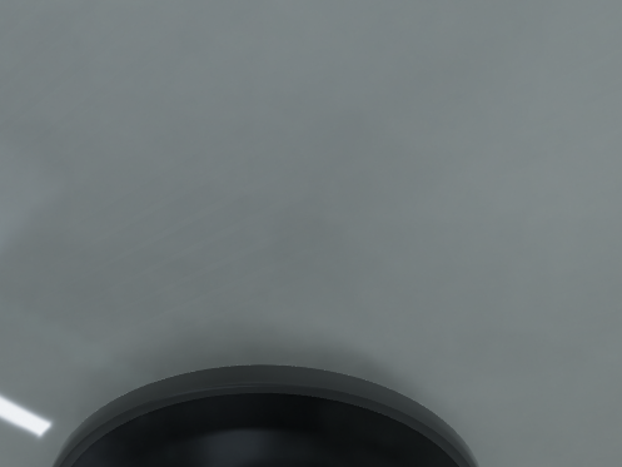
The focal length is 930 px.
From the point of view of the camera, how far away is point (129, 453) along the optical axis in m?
0.113

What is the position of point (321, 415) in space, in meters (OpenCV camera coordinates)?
(0.001, 0.022, 0.110)

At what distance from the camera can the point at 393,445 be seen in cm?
11.3

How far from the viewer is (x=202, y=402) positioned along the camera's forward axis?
0.359ft

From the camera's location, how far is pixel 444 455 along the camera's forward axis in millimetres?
116

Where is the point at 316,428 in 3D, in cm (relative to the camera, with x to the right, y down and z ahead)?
(0.1, 2.4, 11.1)

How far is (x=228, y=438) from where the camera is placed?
0.110 metres

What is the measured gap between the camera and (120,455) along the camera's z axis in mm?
114

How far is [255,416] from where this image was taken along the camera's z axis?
110 millimetres

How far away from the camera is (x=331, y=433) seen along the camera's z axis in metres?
0.111

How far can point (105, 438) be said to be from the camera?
113mm

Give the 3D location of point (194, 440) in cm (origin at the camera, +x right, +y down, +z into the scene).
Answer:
(-1.4, 2.5, 11.1)
